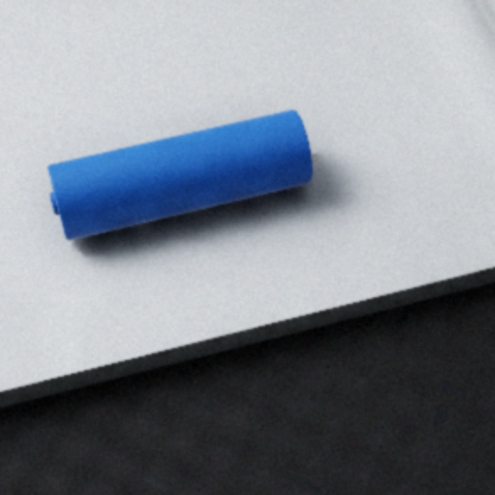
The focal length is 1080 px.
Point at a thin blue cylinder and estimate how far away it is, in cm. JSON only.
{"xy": [206, 181], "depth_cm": 20.7}
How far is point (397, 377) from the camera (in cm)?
20.8
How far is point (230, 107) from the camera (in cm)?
23.2
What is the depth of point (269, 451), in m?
0.20
